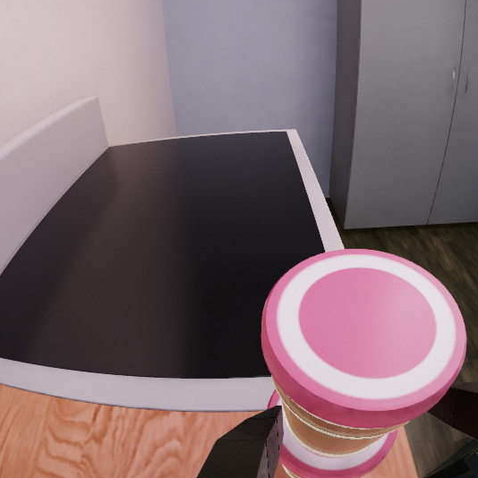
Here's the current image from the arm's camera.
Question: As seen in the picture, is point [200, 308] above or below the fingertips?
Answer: Point [200, 308] appears above the fingertips in the picture.

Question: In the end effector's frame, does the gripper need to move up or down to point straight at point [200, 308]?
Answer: It's up in the gripper's frame.

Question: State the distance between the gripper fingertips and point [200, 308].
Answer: That's about 0.250 m.

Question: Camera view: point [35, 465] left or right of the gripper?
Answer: From what I can see, left.

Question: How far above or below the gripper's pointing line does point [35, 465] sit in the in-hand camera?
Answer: Should be 0.124 m down.

